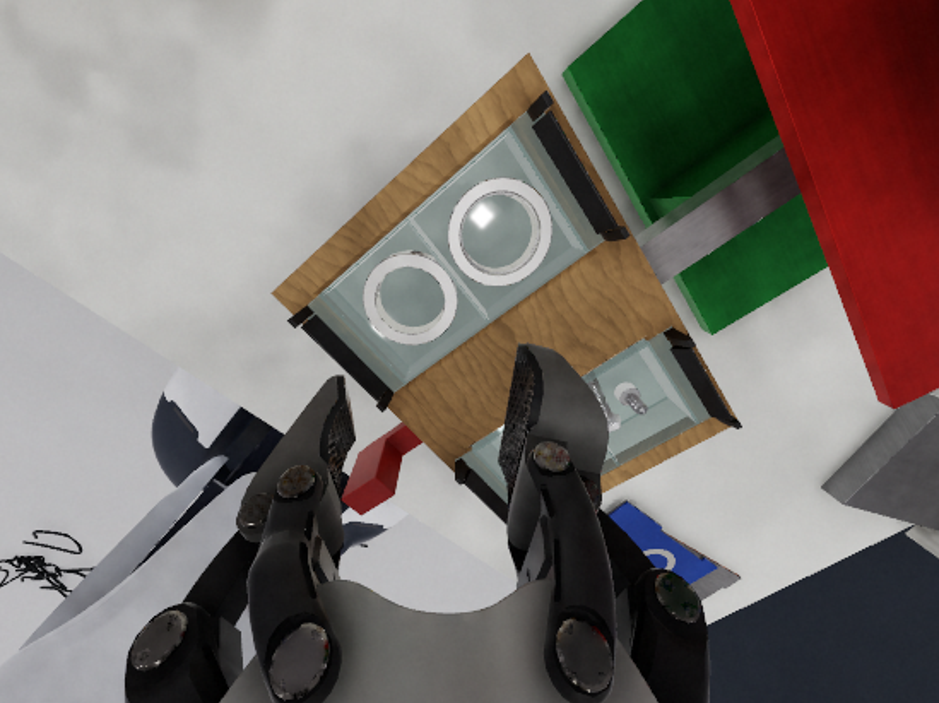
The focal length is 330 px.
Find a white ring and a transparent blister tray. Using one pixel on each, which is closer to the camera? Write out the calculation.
White ring: pixel (421, 262), depth ≈ 16.1 cm
Transparent blister tray: pixel (669, 406), depth ≈ 20.6 cm
Comparison: 16.1 < 20.6
Closer: white ring
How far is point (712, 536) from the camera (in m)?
0.331
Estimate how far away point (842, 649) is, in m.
0.676
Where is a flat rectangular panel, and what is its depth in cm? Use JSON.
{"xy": [726, 578], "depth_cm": 34.9}
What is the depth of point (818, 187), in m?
0.110
